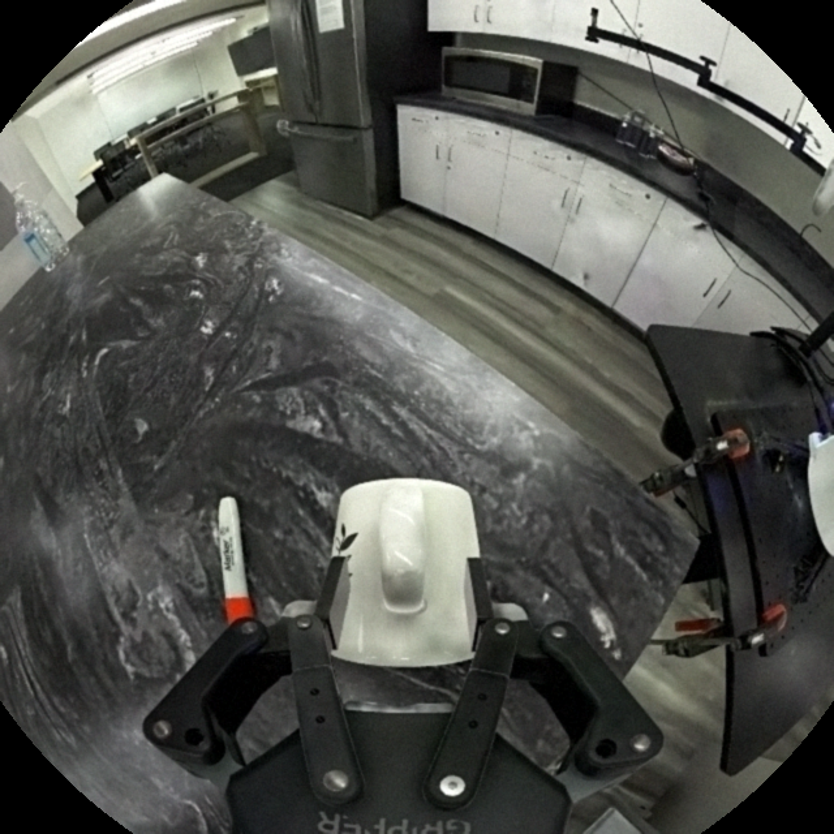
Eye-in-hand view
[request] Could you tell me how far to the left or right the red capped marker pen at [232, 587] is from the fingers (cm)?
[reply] left by 14.1
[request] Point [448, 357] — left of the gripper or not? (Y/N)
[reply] N
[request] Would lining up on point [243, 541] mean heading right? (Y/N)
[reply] N
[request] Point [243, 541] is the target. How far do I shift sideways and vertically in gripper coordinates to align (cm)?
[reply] left by 14.4, then down by 6.6
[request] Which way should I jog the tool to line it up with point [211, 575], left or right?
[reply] left
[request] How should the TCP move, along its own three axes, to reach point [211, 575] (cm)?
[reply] left by 17.3, then down by 9.1, then forward by 7.5
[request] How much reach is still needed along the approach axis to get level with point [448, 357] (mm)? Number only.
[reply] 227
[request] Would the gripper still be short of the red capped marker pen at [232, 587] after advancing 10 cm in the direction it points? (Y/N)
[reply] N
